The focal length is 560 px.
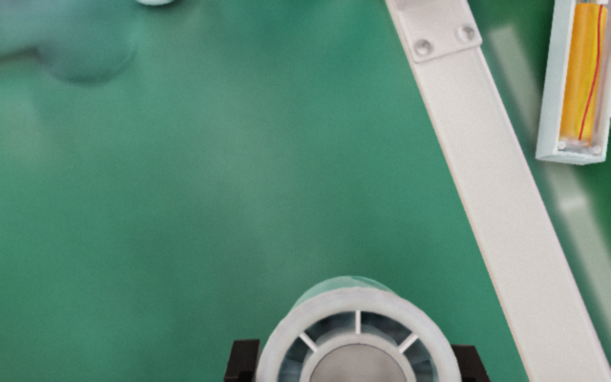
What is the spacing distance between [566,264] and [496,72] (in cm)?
11.0

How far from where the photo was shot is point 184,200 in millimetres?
299

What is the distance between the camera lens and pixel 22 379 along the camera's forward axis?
284 millimetres

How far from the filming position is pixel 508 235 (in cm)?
29.3

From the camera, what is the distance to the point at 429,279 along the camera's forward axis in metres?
0.290

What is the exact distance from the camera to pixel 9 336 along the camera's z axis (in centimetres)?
28.8

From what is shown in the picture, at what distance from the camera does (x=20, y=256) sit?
0.295 meters

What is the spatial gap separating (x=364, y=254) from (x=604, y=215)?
5.12 inches

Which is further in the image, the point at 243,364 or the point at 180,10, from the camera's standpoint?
the point at 180,10

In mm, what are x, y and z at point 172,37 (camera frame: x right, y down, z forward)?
(-75, -86, 315)

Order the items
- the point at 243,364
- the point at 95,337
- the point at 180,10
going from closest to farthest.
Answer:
1. the point at 243,364
2. the point at 95,337
3. the point at 180,10

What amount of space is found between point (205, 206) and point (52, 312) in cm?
9.5

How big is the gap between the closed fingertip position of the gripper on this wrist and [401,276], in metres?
0.118

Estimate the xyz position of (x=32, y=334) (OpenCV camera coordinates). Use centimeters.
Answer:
(-13.9, 7.3, 28.8)

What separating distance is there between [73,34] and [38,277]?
0.135 meters

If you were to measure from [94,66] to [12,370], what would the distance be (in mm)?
165

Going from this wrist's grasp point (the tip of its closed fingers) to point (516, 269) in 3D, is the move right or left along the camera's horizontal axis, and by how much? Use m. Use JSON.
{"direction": "right", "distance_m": 0.093}

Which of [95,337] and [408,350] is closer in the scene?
[408,350]

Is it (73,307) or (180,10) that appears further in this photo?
(180,10)

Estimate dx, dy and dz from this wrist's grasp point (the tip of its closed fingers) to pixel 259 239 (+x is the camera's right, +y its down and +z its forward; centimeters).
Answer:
(-3.9, -2.9, 11.7)

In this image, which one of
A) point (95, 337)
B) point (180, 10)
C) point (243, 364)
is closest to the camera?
point (243, 364)

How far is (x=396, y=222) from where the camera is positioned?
295mm

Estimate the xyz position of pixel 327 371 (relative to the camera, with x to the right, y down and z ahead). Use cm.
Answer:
(0.6, 5.1, 15.8)

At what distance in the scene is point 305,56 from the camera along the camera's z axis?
1.024ft

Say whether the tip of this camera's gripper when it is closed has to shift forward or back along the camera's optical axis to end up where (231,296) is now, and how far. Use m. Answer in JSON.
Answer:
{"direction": "forward", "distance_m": 0.112}

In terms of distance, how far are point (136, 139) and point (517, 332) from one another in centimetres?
22.3

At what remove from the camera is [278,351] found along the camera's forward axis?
158 millimetres
